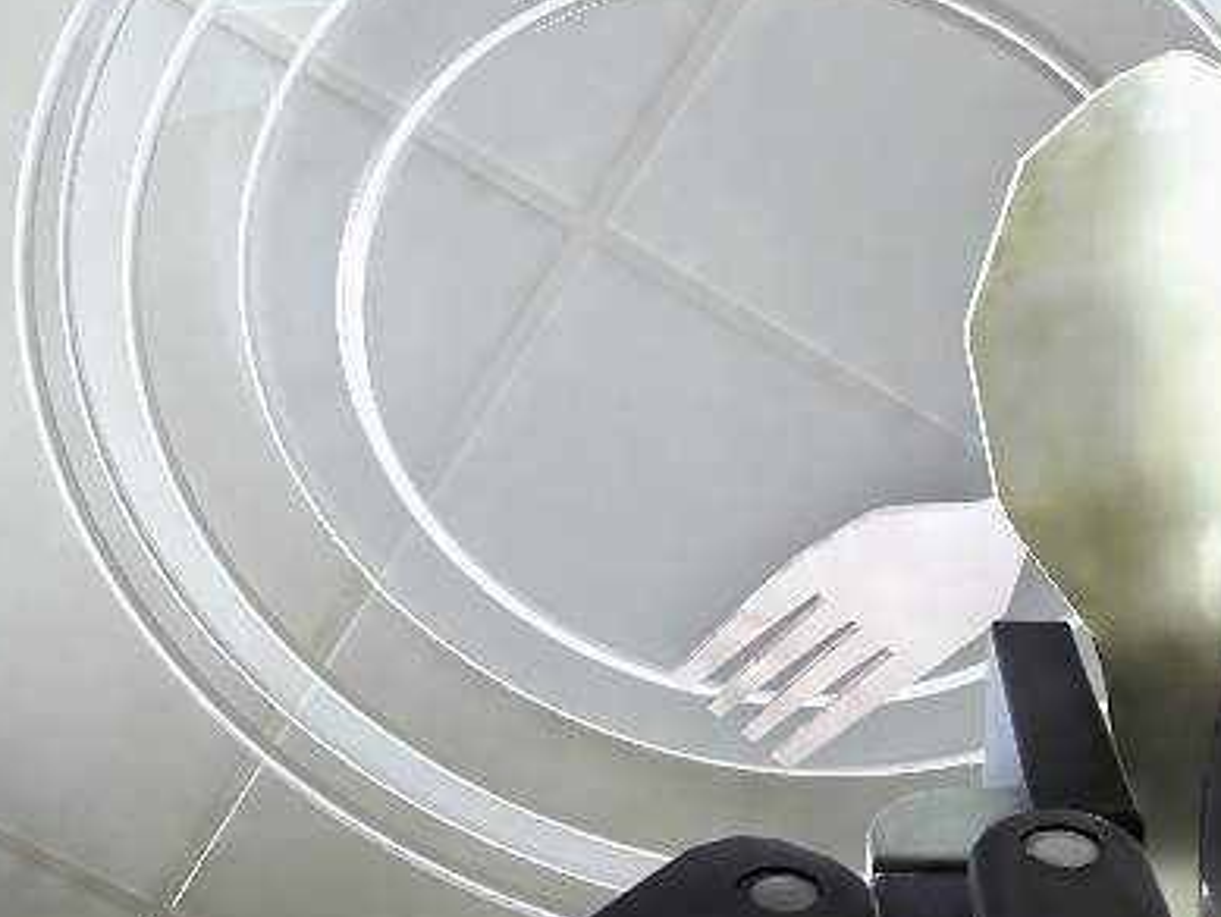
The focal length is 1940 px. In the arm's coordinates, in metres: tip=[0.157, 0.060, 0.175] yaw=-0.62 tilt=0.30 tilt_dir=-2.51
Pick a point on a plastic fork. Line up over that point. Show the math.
Plastic fork: at (940, 595)
Where the gripper would land: (1100, 302)
Gap right in the picture: about -0.016 m
Gap up in the picture: about -0.045 m
Picture right, in the arm's axes = (cos(yaw), sin(yaw)) = (cos(-0.62), sin(-0.62)) = (0.814, -0.581)
Picture up, in the arm's axes = (-sin(yaw), cos(yaw)) = (0.581, 0.814)
Move = gap right * picture right + gap up * picture up = -0.016 * (0.814, -0.581) + (-0.045) * (0.581, 0.814) = (-0.039, -0.027) m
New position = tip + move = (0.157, 0.060) + (-0.039, -0.027) = (0.118, 0.033) m
Length of the move = sqrt((-0.039)^2 + (-0.027)^2) = 0.047 m
Lined up before moving (within 0.02 m)? 0.047 >= 0.02, so no
